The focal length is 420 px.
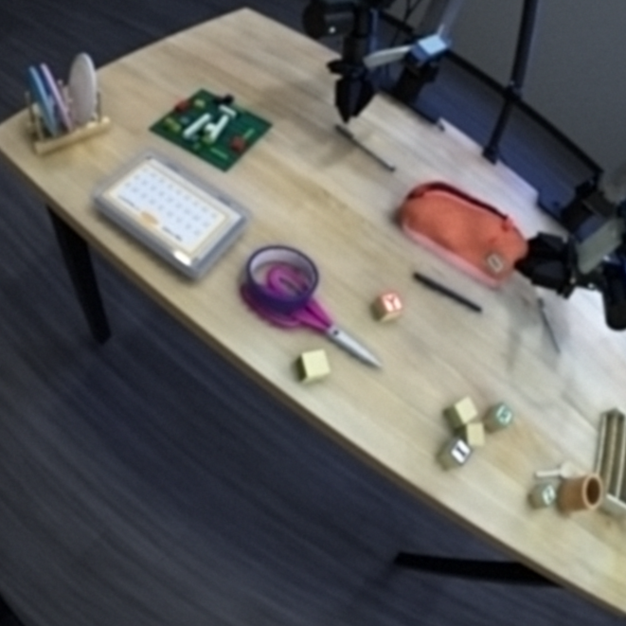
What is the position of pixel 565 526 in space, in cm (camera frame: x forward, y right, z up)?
(53.6, 41.7, -35.1)

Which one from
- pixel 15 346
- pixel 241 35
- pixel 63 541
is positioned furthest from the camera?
pixel 15 346

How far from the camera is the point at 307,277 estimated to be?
0.556 m

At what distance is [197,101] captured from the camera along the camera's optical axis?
64.1 cm

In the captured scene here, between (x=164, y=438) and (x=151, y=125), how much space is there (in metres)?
0.979

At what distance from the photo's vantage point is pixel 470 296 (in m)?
0.659

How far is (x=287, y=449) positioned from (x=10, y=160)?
1170 mm

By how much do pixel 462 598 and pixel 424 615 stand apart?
0.176 m

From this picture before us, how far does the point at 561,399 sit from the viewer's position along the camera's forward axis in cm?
63.6

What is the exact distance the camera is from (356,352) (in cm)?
53.7

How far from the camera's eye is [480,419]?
1.859 ft

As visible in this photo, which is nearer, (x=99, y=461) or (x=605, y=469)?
(x=605, y=469)

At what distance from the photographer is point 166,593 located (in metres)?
1.029

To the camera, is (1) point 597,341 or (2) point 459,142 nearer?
(1) point 597,341

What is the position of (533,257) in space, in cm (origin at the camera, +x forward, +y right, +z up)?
(64.6, 38.2, 8.4)

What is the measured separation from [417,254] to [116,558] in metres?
1.187

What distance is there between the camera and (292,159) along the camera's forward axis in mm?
663

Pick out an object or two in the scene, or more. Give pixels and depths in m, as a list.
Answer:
- pink scissors [310,317]: 0.530 m
- clear plastic box [162,187]: 0.510 m
- zippered bag [475,226]: 0.621 m
